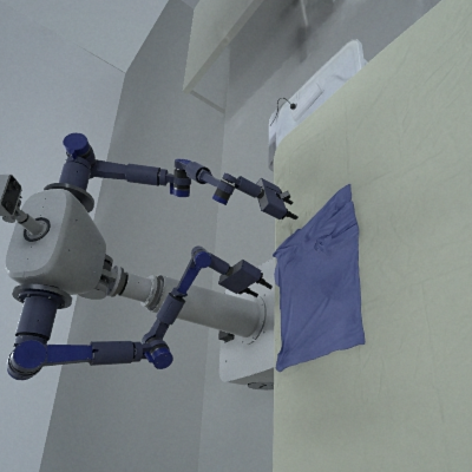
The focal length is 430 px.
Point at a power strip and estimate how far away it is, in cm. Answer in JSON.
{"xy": [297, 115], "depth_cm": 223.2}
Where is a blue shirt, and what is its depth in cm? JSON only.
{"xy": [315, 328], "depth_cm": 147.1}
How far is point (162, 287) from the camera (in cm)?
176.1
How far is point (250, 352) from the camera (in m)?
2.008
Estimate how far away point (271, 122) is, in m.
2.479
